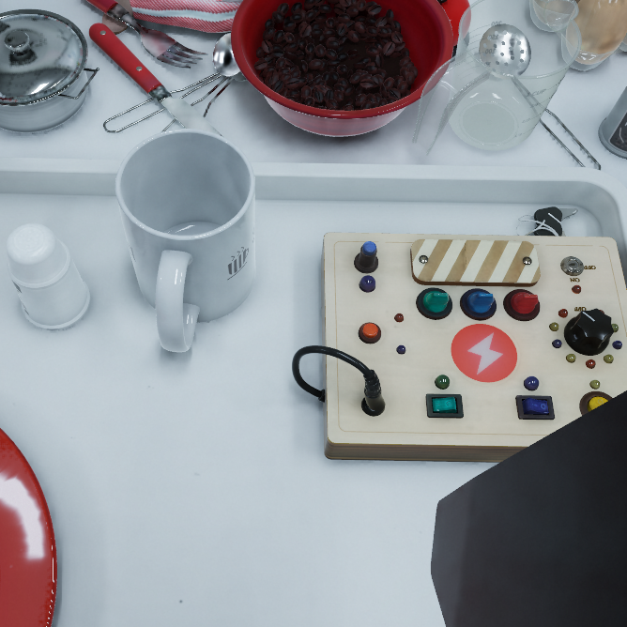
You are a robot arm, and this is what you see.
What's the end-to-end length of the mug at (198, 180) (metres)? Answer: Somewhere around 0.123 m.
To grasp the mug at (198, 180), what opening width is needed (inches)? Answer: 3.1 in wide.
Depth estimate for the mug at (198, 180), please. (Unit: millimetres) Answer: 509 mm or so.
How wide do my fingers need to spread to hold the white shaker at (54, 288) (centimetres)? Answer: Probably around 3.9 cm.
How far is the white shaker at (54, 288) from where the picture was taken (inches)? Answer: Roughly 18.9 in.
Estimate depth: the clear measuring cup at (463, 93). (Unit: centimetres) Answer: The clear measuring cup at (463, 93) sits about 51.5 cm away.
